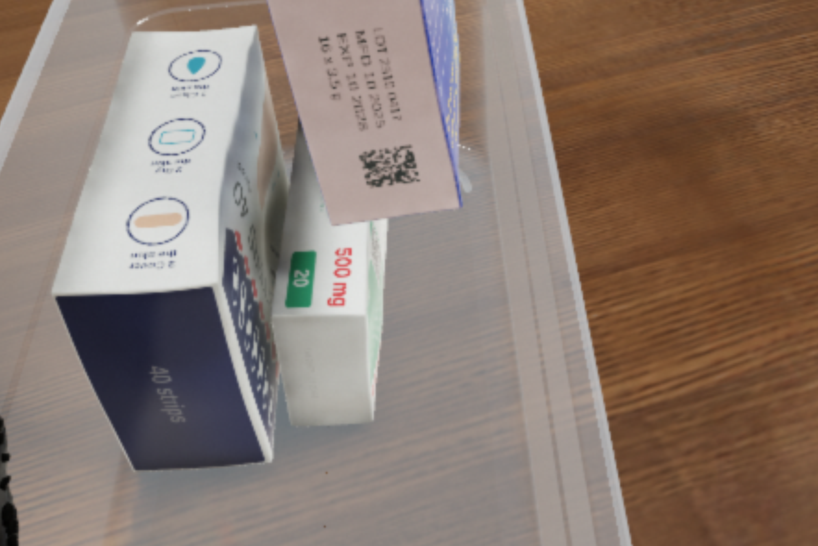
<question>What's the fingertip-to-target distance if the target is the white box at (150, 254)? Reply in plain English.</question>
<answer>It's 164 mm.</answer>
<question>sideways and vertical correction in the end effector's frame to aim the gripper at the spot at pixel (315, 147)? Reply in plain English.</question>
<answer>It's 32 mm left and 24 mm down.</answer>
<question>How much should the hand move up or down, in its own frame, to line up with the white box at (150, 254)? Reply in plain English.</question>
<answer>Go 59 mm down.</answer>
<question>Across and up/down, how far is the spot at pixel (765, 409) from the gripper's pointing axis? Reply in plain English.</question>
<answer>Go 86 mm right and 128 mm down.</answer>
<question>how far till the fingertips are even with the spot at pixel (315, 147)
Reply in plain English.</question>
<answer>About 120 mm.</answer>
